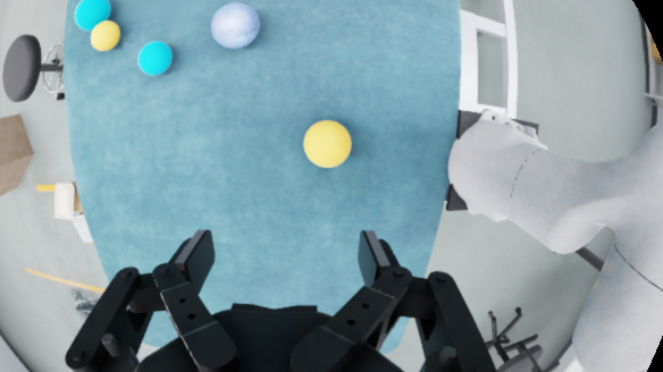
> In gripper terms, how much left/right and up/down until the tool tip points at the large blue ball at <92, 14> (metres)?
Left 0.302 m; up 0.249 m
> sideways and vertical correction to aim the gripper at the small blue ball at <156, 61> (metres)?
Left 0.184 m; up 0.146 m
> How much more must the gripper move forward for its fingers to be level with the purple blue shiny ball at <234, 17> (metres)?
0.176 m
